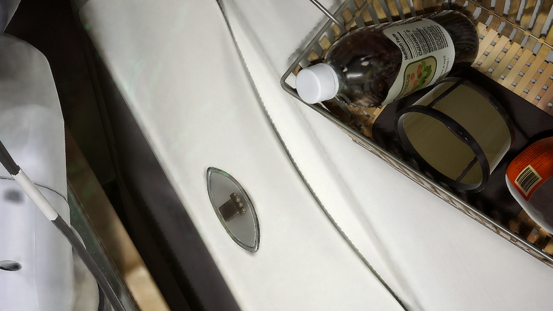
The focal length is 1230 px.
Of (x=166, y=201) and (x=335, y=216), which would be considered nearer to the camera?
(x=335, y=216)

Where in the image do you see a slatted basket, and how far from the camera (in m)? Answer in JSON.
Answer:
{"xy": [538, 242], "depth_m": 1.064}

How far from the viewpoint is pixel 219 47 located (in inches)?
46.36

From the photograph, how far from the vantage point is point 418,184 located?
1.09 metres

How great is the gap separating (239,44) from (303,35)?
0.07m

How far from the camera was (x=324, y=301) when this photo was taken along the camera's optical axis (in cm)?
109.2

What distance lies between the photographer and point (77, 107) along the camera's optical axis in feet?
7.03

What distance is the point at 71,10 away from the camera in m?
2.22

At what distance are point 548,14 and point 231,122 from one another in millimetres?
318

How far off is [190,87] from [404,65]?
24.6 centimetres

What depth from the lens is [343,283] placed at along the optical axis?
1087mm

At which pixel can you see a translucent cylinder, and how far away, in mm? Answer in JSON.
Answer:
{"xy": [456, 129], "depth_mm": 988}

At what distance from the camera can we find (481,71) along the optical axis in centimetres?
113.4

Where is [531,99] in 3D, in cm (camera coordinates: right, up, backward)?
(23.2, 5.1, -112.3)

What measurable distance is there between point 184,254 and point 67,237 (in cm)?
77.4

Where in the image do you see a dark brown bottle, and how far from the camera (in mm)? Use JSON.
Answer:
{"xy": [378, 81], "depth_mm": 1014}

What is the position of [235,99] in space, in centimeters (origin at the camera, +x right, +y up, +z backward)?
(-3.8, 5.3, -116.1)

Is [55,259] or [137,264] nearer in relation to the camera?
[55,259]

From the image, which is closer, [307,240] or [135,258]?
[307,240]

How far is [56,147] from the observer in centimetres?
81.5
